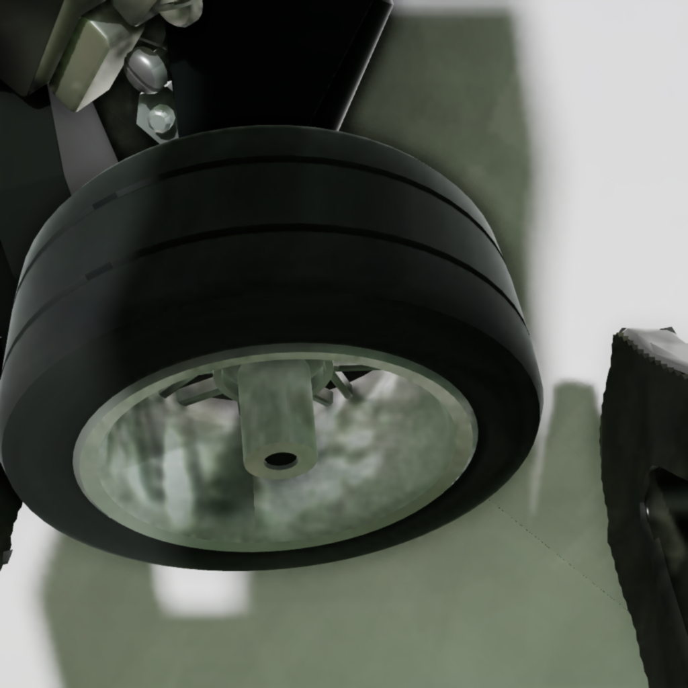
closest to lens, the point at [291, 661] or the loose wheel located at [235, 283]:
The loose wheel located at [235, 283]
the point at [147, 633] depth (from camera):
12.9 centimeters
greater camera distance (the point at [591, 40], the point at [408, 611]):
The point at [408, 611]
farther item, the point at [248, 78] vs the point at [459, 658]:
The point at [459, 658]
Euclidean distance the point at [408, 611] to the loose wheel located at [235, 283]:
8.6 centimeters
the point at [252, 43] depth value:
7.2 centimeters
